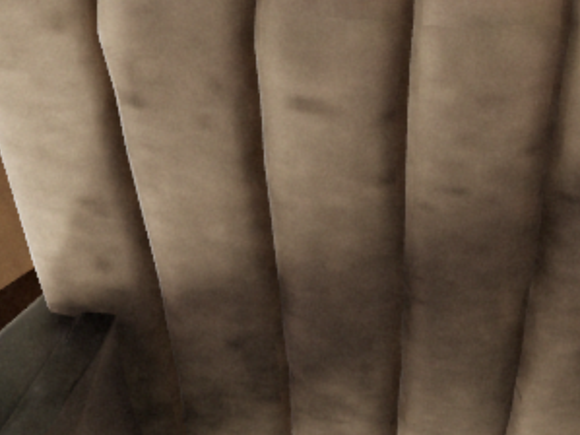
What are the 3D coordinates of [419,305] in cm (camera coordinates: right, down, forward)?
(1.0, 0.7, 11.3)

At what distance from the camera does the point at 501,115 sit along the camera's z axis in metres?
0.092

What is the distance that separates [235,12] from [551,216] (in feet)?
0.091

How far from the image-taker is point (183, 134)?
9.9 cm

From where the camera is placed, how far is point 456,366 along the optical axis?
120 mm

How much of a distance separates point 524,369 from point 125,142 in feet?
0.131

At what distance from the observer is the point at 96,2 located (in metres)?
0.092

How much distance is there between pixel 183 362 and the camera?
0.126m

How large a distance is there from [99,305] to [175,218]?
1.7 centimetres

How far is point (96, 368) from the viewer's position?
11.4cm

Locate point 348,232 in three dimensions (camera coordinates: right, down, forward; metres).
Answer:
(0.004, 0.001, 0.106)

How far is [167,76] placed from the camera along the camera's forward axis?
9.4cm

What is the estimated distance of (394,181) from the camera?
0.332ft

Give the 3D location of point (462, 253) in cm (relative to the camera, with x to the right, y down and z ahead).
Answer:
(1.2, 0.3, 10.6)

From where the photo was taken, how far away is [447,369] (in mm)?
120
